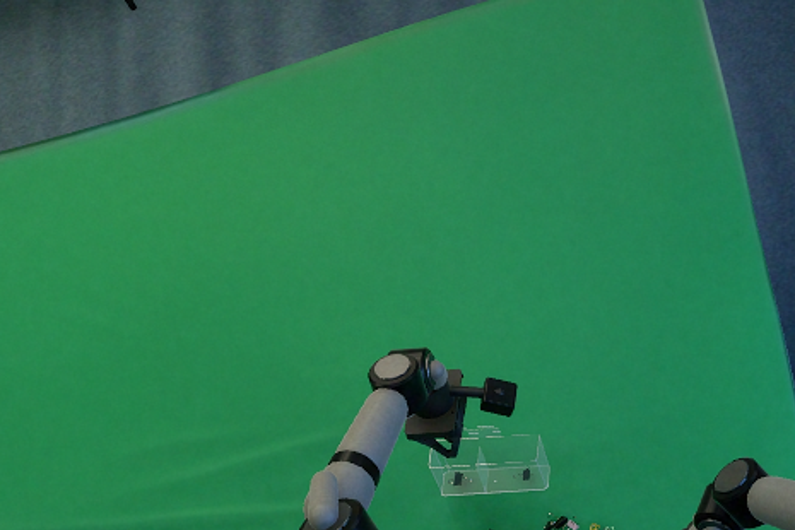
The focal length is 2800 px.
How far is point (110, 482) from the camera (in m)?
3.866
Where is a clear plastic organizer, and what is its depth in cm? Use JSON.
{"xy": [518, 462], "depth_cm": 362.3}
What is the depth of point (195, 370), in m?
3.963
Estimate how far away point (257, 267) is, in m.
4.063
